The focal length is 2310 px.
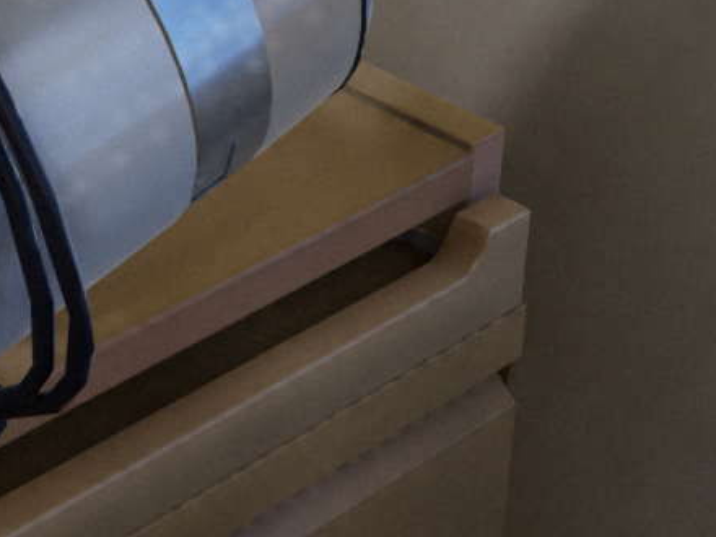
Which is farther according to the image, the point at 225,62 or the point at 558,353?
the point at 558,353

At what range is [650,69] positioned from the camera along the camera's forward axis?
919 millimetres

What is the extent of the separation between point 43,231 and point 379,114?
47.6 centimetres

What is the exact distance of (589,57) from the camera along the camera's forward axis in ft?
3.079

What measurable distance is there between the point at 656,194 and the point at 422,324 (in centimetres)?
17.3

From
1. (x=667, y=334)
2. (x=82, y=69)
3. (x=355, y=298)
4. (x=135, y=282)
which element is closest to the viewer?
(x=82, y=69)

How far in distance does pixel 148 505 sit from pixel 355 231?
124mm

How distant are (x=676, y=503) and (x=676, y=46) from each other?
210 mm

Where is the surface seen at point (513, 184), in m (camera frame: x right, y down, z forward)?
(0.067, -0.036, 0.996)

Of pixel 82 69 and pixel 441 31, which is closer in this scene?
pixel 82 69

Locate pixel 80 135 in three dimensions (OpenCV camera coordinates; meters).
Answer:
(-0.047, -0.022, 0.388)

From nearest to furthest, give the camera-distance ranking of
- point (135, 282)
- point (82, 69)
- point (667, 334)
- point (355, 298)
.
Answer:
point (82, 69) → point (135, 282) → point (355, 298) → point (667, 334)

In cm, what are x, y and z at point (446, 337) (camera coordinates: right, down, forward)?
(3.2, 2.5, 82.3)

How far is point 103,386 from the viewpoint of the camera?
0.721m

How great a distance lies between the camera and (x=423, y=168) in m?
0.814

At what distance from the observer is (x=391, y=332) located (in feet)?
2.608

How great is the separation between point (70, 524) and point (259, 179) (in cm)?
15.6

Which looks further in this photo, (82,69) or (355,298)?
(355,298)

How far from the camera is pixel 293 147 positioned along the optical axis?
2.698 ft

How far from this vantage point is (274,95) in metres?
0.422

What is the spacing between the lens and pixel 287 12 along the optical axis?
41.3 cm

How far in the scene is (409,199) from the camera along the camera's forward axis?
805mm

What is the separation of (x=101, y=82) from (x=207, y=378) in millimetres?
388
